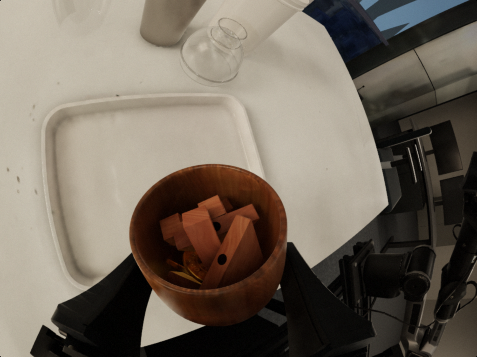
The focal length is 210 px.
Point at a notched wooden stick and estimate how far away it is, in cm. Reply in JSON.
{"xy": [201, 223], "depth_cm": 8.3}
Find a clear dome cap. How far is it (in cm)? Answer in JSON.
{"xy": [210, 47], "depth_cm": 20.0}
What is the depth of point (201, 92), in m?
0.244
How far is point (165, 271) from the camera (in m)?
0.112
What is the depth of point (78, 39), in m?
0.161
